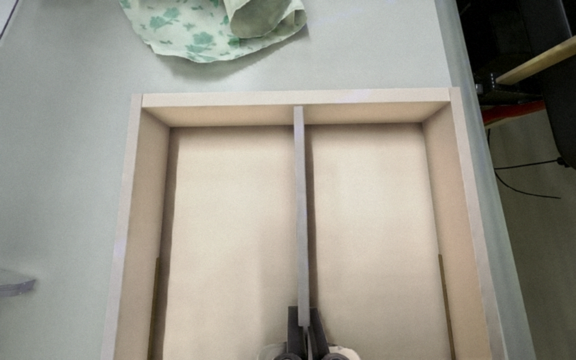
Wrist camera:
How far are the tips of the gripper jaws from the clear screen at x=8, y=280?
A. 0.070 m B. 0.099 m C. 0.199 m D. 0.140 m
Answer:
C.
